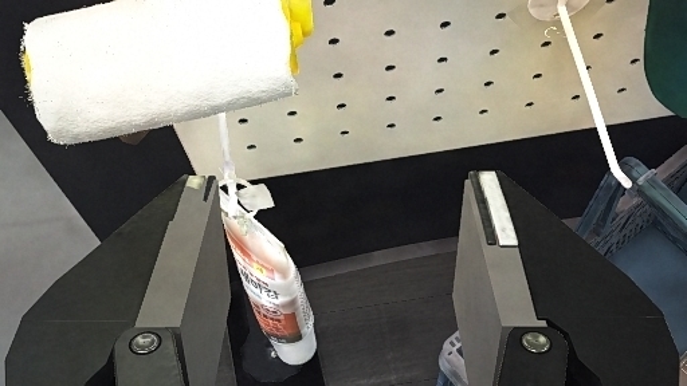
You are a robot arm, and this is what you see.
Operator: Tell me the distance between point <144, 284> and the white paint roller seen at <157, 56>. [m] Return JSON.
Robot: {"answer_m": 0.135}
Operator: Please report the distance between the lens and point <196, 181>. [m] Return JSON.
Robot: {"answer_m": 0.128}
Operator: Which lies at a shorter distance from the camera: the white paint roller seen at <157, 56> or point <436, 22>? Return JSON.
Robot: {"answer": "white paint roller seen at <157, 56>"}
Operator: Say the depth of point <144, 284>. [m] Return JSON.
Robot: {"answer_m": 0.106}
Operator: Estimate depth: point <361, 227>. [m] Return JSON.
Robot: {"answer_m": 0.703}
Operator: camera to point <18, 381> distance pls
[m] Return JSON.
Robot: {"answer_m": 0.091}
